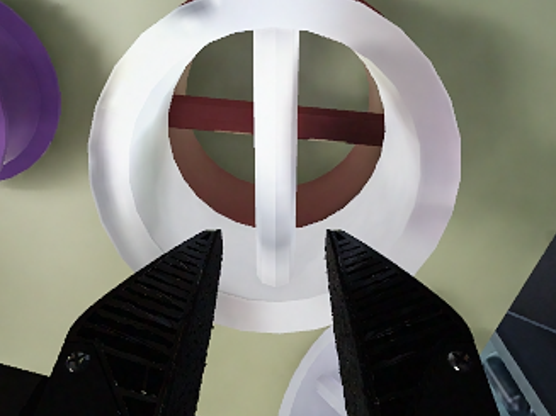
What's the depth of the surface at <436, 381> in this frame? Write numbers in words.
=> Ninety-eight millimetres.
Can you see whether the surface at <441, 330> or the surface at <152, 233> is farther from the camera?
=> The surface at <152, 233>.
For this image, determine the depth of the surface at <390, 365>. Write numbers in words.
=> One hundred one millimetres.
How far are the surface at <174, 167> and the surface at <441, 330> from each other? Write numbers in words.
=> One hundred fifty-five millimetres.
